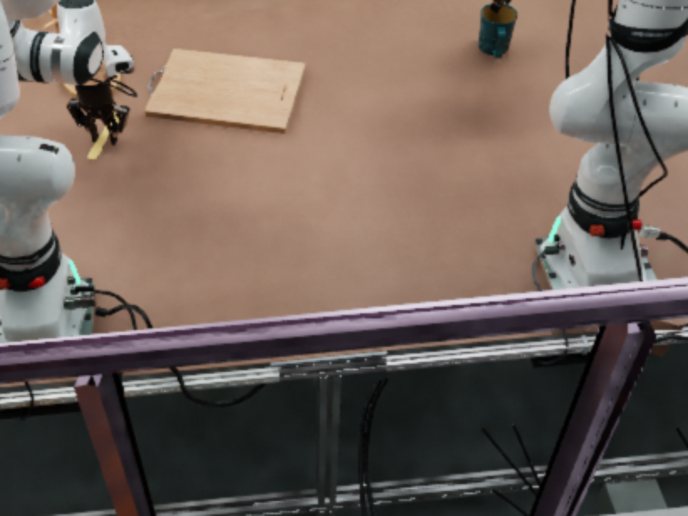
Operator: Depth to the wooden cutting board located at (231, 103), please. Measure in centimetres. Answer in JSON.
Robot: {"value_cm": 213}
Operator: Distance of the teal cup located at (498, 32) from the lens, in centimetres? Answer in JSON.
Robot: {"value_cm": 223}
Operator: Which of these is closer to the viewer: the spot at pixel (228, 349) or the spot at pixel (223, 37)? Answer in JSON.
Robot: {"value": "spot at pixel (228, 349)"}
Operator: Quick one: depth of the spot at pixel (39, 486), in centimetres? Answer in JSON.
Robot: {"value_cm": 232}
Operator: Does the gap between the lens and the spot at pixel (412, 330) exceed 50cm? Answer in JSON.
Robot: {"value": true}
